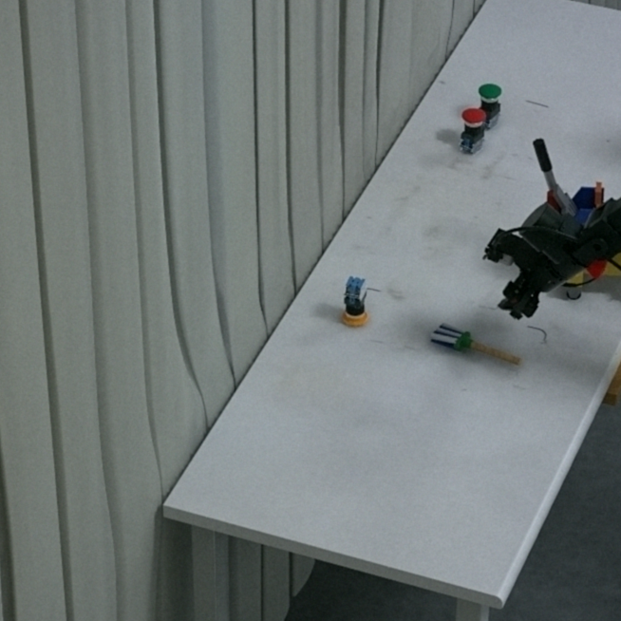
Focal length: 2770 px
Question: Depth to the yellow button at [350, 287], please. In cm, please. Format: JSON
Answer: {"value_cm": 442}

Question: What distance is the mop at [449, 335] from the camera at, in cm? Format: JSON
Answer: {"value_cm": 441}

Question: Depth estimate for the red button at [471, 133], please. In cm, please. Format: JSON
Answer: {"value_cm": 481}

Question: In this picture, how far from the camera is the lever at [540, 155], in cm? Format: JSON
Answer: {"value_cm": 444}

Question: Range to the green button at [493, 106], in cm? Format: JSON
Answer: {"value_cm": 486}

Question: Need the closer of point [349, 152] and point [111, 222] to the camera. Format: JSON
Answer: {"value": "point [111, 222]"}

